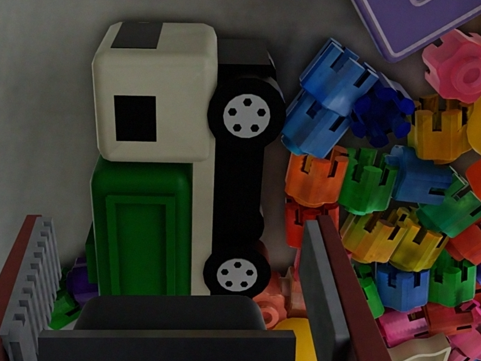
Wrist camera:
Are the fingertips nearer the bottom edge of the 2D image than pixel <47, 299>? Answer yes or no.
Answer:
No.
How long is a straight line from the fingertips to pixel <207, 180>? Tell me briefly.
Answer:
Around 0.023 m to pixel <207, 180>.
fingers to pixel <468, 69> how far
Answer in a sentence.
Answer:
It measures 0.098 m.
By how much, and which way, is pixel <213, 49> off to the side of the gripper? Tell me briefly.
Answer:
Estimate: 0.009 m right.
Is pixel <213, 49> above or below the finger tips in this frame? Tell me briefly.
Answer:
Pixel <213, 49> appears above the finger tips in the frame.
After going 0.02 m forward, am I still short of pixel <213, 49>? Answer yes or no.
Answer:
Yes
